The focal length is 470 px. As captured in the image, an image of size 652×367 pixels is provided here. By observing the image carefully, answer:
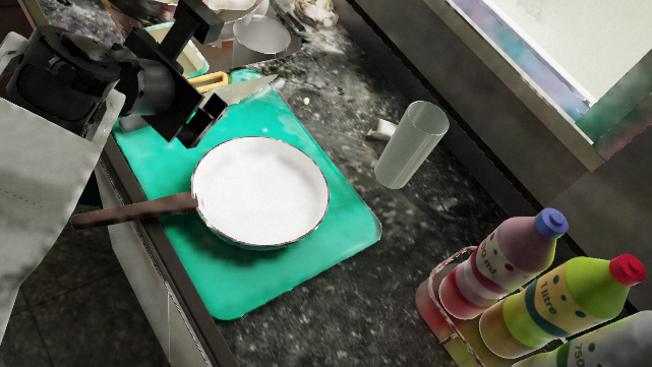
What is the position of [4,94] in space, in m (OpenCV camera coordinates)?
(-0.754, -0.209, 1.109)

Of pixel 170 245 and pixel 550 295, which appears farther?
pixel 170 245

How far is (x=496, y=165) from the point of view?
79.9 centimetres

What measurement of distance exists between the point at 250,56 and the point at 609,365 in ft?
2.46

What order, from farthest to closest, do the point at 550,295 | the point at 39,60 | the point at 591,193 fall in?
the point at 591,193 → the point at 550,295 → the point at 39,60

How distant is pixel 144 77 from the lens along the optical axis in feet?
1.46

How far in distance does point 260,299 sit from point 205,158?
0.22m

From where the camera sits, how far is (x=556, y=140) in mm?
715

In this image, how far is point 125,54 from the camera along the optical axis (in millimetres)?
402

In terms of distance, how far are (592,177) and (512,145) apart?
0.14 metres

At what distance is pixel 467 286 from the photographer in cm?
60.0

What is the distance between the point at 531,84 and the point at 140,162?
601 millimetres

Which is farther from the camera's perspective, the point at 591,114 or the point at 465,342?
the point at 591,114

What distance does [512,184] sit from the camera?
78.3 cm

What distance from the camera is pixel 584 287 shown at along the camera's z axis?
501mm

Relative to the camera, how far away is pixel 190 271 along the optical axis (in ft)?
1.96

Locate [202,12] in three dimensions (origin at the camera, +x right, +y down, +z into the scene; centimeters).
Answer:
(-12.2, -16.9, 46.8)

